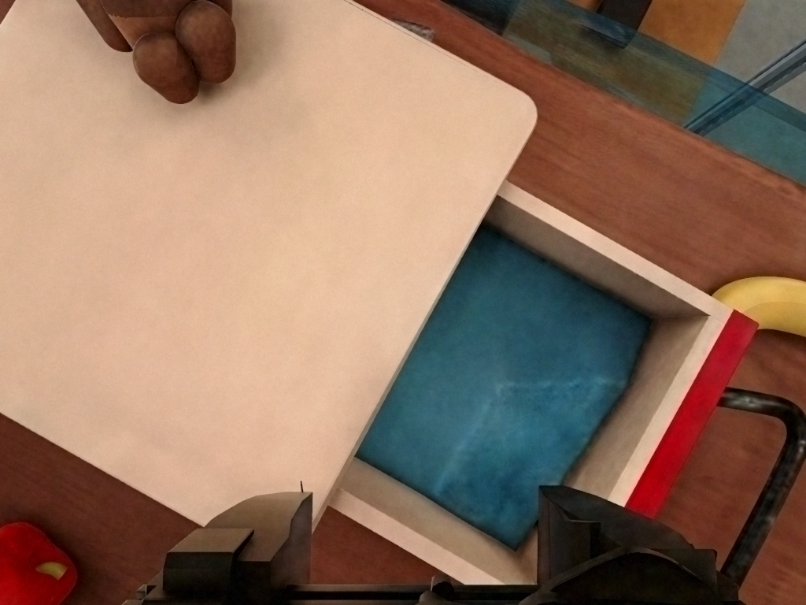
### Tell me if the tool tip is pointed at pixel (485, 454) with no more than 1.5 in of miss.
Yes

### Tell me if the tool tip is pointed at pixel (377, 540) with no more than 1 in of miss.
No

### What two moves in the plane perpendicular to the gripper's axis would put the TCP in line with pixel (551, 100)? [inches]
It's 2.5 in right and 6.2 in up.

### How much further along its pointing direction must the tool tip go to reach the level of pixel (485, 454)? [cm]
It's 8.7 cm.

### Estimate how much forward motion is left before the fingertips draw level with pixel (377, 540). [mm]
130 mm forward.

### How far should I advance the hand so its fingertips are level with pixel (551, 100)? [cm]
Roughly 12.4 cm ahead of the tips.

